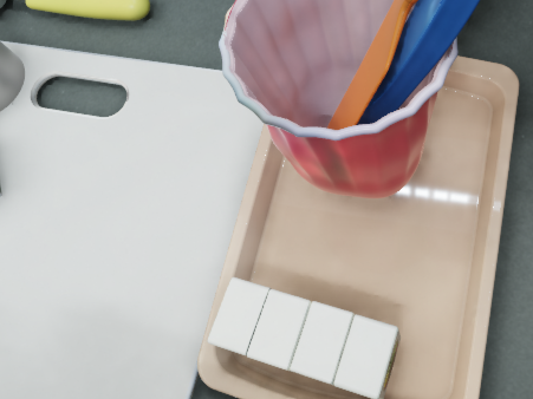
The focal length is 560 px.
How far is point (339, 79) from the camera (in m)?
0.326
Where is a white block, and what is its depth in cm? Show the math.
Pixel: (317, 340)
Endpoints: (310, 377), (333, 307)
Apparent size = √((333 - 310)² + (377 - 307)²) = 74 px
Real size ≈ 3.4 cm
Depth = focal length · real size / apparent size = 560 · 3.4 / 74 = 25.7 cm
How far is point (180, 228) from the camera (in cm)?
33.2
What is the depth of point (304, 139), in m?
0.234
